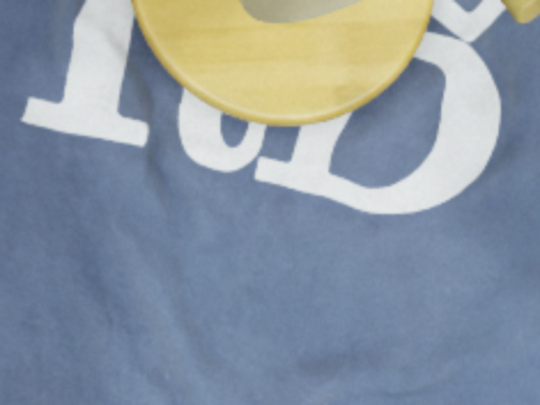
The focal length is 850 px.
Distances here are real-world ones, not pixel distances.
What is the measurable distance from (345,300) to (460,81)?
0.452 ft

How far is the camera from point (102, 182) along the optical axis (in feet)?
1.50

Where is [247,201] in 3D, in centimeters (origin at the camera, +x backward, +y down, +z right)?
(-46.2, 0.0, -1.2)

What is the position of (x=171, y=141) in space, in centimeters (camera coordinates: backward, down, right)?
(-45.8, -3.2, -5.1)

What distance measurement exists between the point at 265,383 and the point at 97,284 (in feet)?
0.34

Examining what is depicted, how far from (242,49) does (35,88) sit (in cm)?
10.9

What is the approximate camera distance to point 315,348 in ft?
1.52

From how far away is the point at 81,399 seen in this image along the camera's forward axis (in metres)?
0.45

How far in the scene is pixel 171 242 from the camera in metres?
0.46

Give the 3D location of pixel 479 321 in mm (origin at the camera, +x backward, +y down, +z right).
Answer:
(-468, 67, 118)

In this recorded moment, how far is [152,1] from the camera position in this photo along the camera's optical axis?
449mm

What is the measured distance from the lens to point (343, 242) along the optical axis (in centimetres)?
46.3

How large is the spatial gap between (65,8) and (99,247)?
12.4 centimetres

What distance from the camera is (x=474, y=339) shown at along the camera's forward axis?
18.37 inches

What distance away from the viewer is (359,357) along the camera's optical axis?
463mm

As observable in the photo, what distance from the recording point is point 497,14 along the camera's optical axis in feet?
1.55
